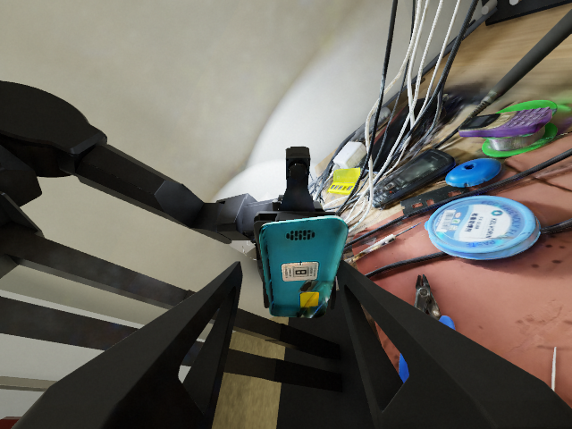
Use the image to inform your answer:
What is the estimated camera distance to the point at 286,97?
1.500ft

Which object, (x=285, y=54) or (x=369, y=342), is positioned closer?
(x=369, y=342)

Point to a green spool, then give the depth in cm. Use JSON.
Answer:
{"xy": [508, 148], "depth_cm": 19.1}

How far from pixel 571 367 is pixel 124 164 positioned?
601mm

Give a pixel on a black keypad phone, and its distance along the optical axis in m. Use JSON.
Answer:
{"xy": [430, 167], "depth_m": 0.240}

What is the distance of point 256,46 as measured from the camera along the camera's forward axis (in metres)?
0.395

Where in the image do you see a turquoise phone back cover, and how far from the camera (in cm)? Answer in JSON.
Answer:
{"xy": [297, 279], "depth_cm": 12.6}

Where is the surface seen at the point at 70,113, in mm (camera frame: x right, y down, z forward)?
(-399, -186, 306)

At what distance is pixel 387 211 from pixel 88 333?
1.855 ft

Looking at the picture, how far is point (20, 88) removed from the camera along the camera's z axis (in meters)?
0.273

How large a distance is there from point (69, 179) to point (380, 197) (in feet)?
3.442

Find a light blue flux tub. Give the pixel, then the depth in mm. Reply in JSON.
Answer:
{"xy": [511, 233], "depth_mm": 144}

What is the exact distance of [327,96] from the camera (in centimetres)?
45.4

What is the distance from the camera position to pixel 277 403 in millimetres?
1019

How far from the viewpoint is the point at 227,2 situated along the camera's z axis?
35.4 centimetres

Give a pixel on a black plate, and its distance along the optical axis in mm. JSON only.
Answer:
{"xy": [445, 189], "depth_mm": 216}

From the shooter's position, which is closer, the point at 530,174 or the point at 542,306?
the point at 542,306

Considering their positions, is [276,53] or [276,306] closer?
[276,306]

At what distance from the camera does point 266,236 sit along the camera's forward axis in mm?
98

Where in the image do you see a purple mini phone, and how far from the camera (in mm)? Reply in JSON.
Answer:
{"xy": [526, 121], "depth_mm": 161}

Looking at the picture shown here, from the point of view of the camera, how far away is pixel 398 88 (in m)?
0.439

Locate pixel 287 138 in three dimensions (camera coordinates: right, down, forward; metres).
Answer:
(0.004, -0.242, 0.523)

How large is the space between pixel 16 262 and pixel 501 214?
0.726 m
